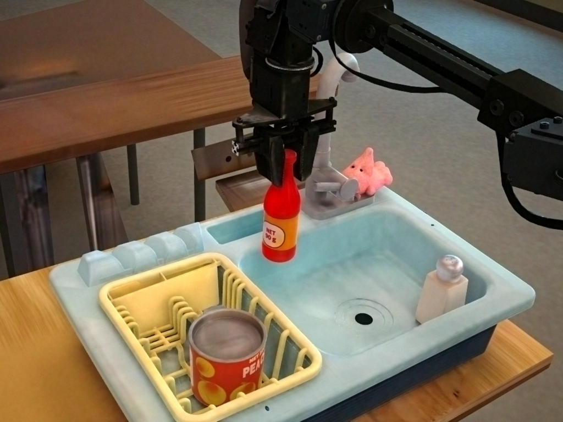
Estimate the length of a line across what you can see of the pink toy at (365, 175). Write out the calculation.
True size ≈ 4.2 cm
Opposite edges: (354, 161), (377, 189)
Size in pixels = sqrt((377 - 354)^2 + (189 - 161)^2) = 36 px
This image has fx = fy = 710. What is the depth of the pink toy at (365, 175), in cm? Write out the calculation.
Depth = focal length * true size / size in pixels = 710 * 4.2 / 36 = 82.8 cm
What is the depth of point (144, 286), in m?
0.658
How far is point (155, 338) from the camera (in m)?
0.642
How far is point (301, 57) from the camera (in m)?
0.557
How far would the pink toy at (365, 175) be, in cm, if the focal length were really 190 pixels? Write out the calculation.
Depth = focal length * true size / size in pixels = 190 * 4.2 / 36 = 22.2 cm
